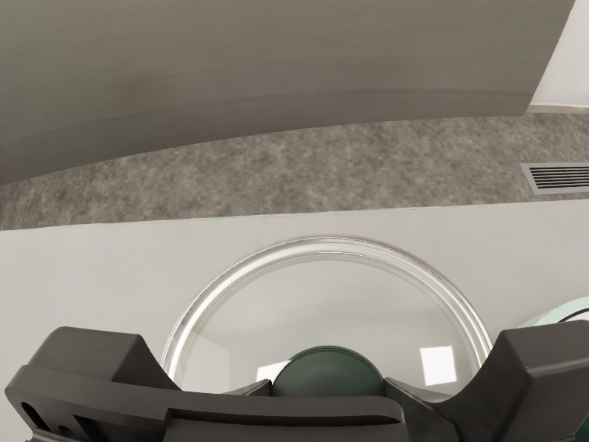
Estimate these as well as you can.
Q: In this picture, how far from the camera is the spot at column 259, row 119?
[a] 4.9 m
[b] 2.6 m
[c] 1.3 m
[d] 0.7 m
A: c
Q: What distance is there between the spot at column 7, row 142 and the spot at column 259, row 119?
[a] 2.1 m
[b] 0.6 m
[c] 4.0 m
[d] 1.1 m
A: d
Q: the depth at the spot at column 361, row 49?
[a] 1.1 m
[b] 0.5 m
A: a
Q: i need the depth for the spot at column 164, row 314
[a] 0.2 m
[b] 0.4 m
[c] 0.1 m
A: b
